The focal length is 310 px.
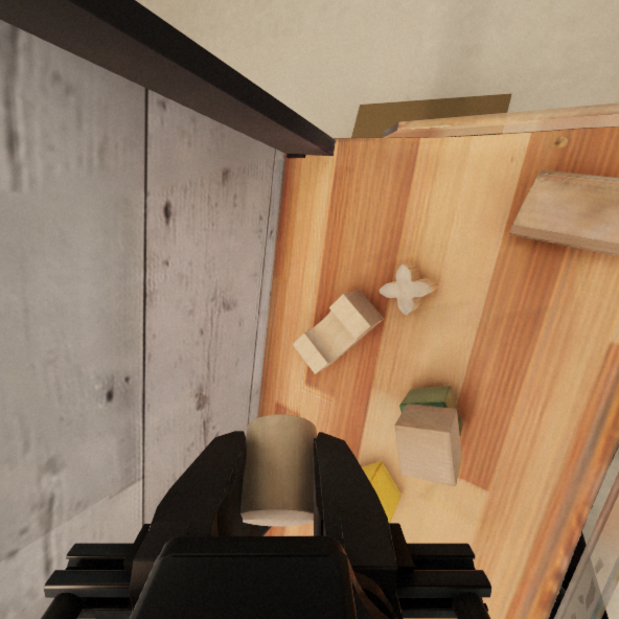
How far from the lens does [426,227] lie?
0.677 ft

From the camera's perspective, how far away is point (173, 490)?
82 mm

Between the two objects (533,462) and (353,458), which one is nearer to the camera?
(353,458)

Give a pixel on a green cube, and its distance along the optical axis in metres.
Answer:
[428, 398], 0.201 metres

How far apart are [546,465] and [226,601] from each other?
0.225 m

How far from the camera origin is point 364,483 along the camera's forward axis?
0.290 feet

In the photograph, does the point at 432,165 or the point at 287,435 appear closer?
the point at 287,435

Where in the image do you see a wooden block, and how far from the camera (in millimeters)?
(322,340), 236 millimeters

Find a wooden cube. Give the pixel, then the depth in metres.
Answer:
(425,439), 0.169 metres

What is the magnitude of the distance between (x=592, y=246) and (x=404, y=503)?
0.214 m

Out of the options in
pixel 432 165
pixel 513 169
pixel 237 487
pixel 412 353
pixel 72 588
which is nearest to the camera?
pixel 72 588

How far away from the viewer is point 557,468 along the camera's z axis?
190 millimetres

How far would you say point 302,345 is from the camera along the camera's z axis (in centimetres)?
23.5

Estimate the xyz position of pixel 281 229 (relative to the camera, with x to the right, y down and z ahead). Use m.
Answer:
(-0.024, -0.070, 0.266)

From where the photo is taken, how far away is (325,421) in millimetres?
273

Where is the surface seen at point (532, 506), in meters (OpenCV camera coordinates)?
(0.140, 0.124, 0.200)

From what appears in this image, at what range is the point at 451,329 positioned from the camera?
0.208 meters

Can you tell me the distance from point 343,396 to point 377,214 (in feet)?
0.485

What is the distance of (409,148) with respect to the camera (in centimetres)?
20.4

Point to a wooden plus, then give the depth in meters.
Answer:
(408,287), 0.194 meters

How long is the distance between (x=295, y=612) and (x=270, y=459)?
67 millimetres
